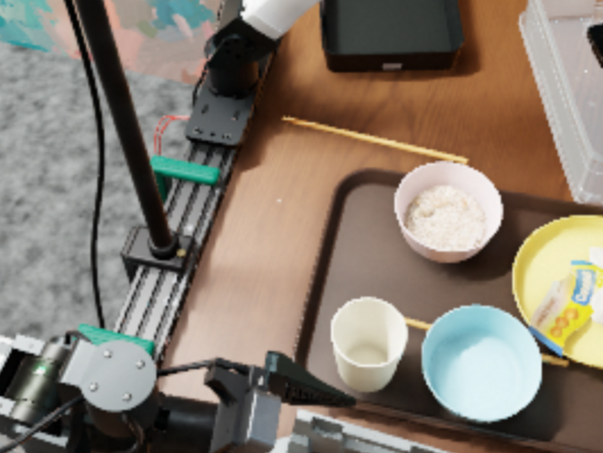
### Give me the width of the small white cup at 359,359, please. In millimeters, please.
Approx. 75 mm.

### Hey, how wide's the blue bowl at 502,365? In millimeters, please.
Approx. 120 mm.

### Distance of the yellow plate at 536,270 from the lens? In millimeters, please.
Approx. 1069 mm.

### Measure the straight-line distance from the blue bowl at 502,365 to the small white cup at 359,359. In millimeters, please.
Approx. 149 mm.

